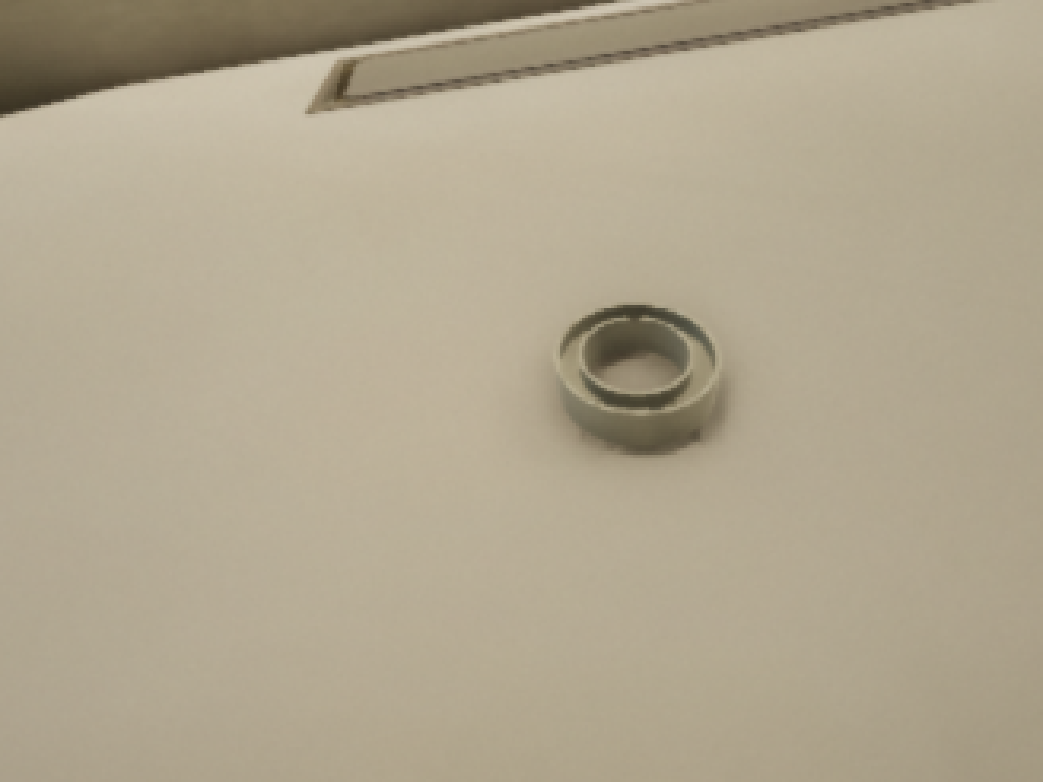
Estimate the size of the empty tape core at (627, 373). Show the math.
Actual size ≈ 3.8 cm
Endpoints: (557, 373), (717, 373)
Size in pixels = 717 - 557 = 160 px
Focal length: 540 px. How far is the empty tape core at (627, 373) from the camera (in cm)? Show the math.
Depth = focal length * actual size / size in pixels = 540 * 3.8 / 160 = 12.8 cm
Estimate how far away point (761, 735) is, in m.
0.082
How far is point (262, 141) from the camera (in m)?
0.327
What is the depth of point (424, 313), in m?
0.174
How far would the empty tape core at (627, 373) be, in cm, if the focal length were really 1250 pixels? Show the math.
Depth = focal length * actual size / size in pixels = 1250 * 3.8 / 160 = 29.7 cm
